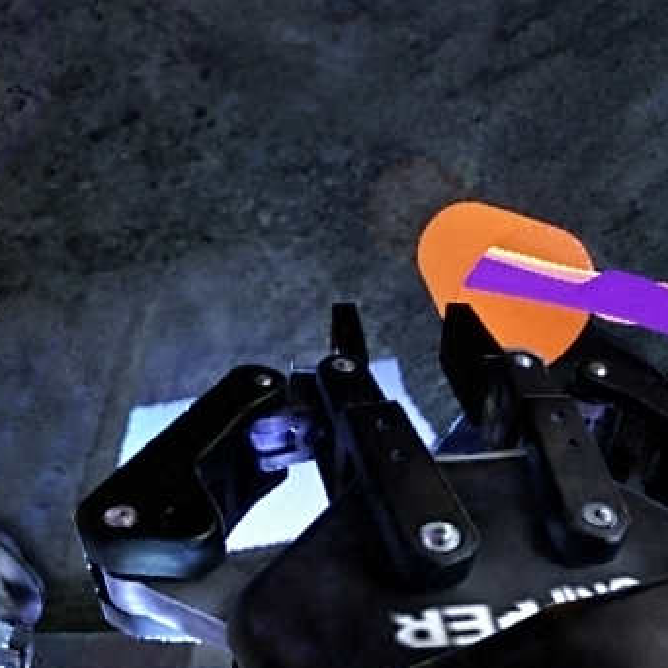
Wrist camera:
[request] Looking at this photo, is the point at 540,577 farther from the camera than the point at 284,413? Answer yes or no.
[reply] no
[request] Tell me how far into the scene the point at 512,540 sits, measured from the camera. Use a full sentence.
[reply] The range from the camera to the point at 512,540 is 8.1 cm.
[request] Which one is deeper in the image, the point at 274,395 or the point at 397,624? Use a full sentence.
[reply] Between the point at 397,624 and the point at 274,395, the greater distance from the camera belongs to the point at 274,395.
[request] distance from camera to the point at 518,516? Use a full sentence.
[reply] In this image, the depth of the point at 518,516 is roughly 8.6 cm.
